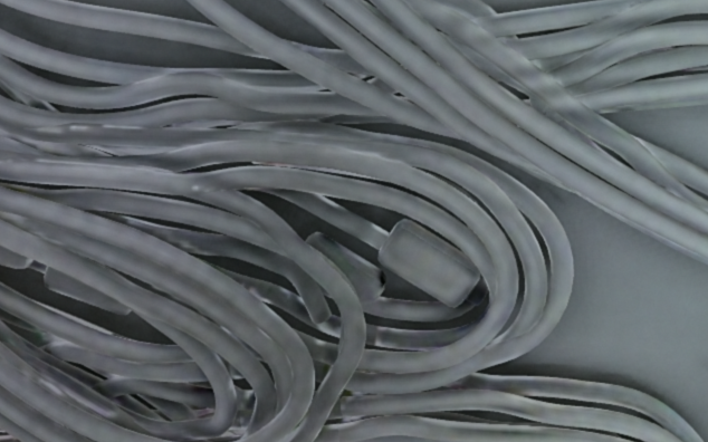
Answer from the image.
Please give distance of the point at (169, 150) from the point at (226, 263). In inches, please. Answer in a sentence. From the point at (169, 150) to the point at (226, 263) it is 1.0 inches.
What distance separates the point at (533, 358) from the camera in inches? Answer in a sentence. The point at (533, 358) is at a depth of 7.8 inches.
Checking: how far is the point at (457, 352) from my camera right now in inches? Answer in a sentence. In this image, the depth of the point at (457, 352) is roughly 7.2 inches.
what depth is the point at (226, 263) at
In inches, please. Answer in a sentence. In camera coordinates, the point at (226, 263) has a depth of 7.8 inches.
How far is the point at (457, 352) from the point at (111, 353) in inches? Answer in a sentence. The distance from the point at (457, 352) to the point at (111, 353) is 2.3 inches.
